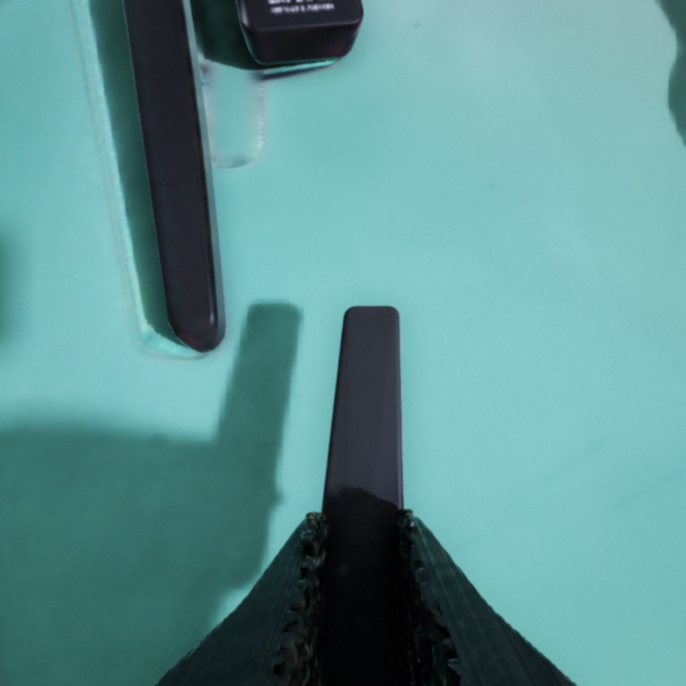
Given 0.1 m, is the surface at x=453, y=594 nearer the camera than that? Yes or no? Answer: Yes.
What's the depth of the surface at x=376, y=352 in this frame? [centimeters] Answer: 11.0
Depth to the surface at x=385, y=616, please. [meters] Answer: 0.090
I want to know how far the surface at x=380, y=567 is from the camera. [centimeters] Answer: 9.3
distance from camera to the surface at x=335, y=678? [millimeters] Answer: 86
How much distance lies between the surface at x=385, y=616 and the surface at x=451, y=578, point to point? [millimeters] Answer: 31
